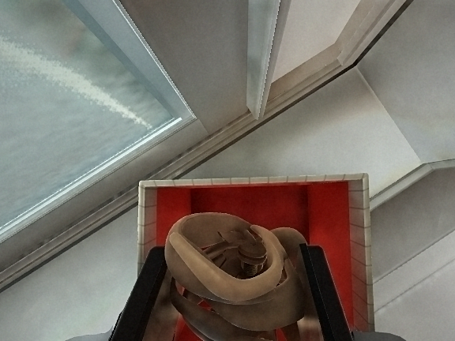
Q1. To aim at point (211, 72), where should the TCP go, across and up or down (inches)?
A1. Left 0.3 inches; up 2.1 inches.

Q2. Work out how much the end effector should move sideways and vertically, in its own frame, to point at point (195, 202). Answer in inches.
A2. Left 1.0 inches; down 1.0 inches.

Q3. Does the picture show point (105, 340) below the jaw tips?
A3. Yes.

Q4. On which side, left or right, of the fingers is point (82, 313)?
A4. Left.

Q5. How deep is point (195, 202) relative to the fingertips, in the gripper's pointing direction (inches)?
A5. 3.3 inches.

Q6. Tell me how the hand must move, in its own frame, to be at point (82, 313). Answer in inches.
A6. Left 3.6 inches; down 3.3 inches; forward 2.2 inches.

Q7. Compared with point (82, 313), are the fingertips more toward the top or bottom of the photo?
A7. Top.

